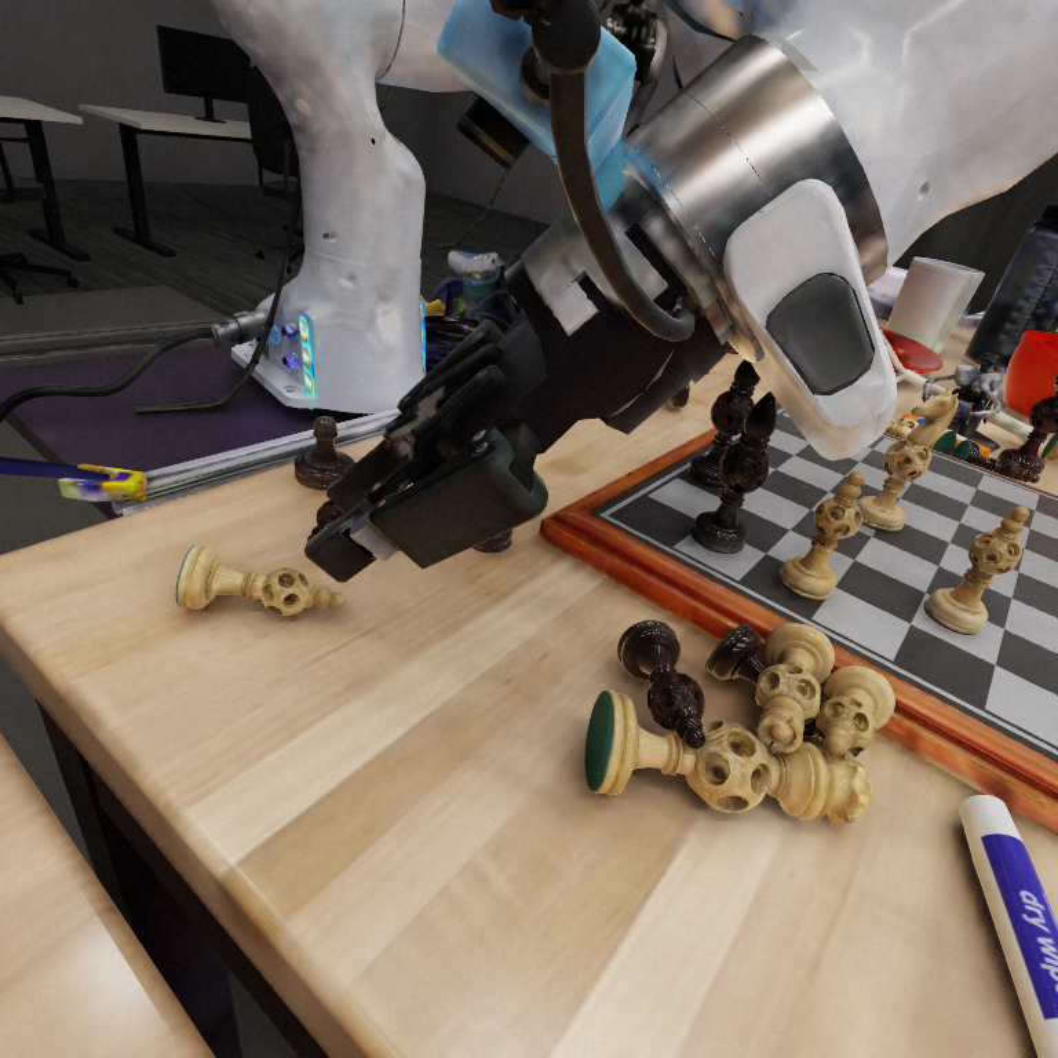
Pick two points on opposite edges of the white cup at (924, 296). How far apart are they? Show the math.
True size ≈ 9.0 cm
Edge pixels: (902, 285), (962, 314)
Size in the image = √((962 - 902)² + (314 - 285)²) = 67 px
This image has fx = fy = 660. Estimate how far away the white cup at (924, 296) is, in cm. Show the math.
Depth = focal length × true size / size in the image = 660 × 9.0 / 67 = 88.7 cm
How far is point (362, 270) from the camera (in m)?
0.604
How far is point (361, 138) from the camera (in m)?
0.541
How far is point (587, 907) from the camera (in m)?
0.211
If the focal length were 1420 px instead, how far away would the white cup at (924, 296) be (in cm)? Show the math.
Depth = focal length × true size / size in the image = 1420 × 9.0 / 67 = 190.7 cm
